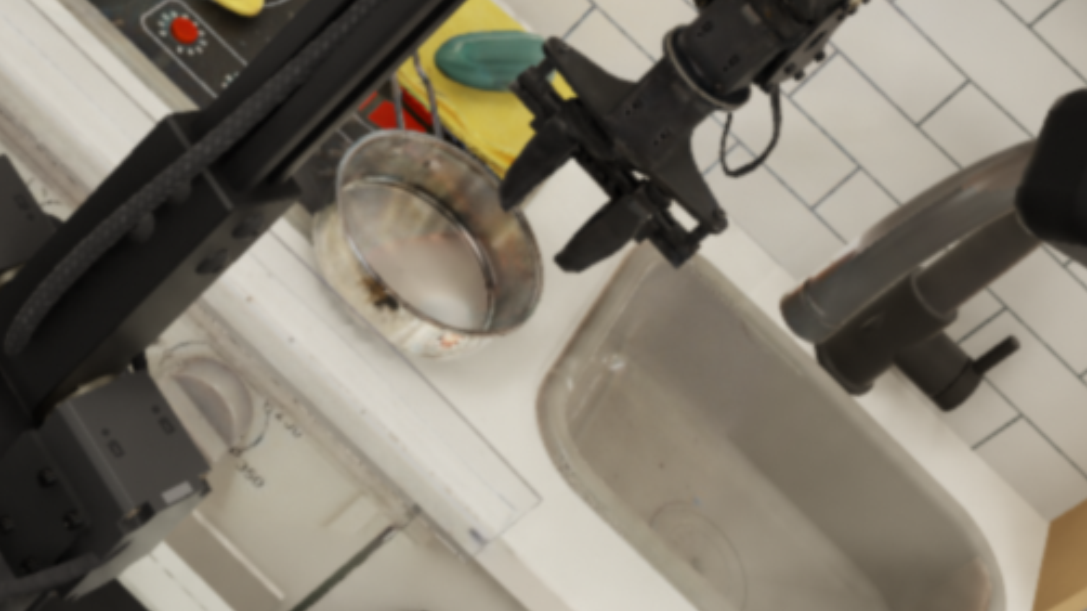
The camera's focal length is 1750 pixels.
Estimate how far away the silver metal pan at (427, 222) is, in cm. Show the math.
Actual size ≈ 9.7 cm
Edges: (355, 141), (487, 342)
Size in pixels = √((487 − 355)² + (342 − 141)²) = 240 px
Distance = focal length × actual size ÷ size in pixels = 1750 × 9.7 ÷ 240 = 70.7 cm
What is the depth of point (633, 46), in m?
0.88
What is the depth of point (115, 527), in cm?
41.0
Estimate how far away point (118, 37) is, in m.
0.70
